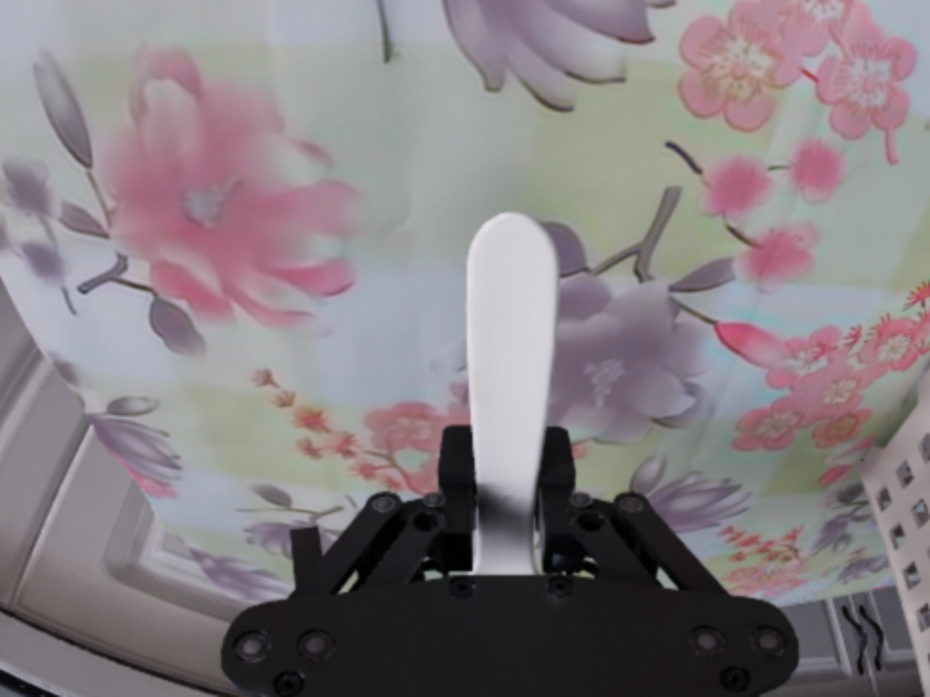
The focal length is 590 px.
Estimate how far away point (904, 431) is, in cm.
19.1
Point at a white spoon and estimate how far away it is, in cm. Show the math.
Pixel: (507, 391)
Edge pixels: (469, 394), (550, 394)
Span in pixels = 550 - 469 = 81 px
Physical span ≈ 1.6 cm
Depth = focal length · physical span / span in pixels = 590 · 1.6 / 81 = 11.7 cm
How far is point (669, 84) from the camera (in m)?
0.122
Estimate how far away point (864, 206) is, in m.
0.140
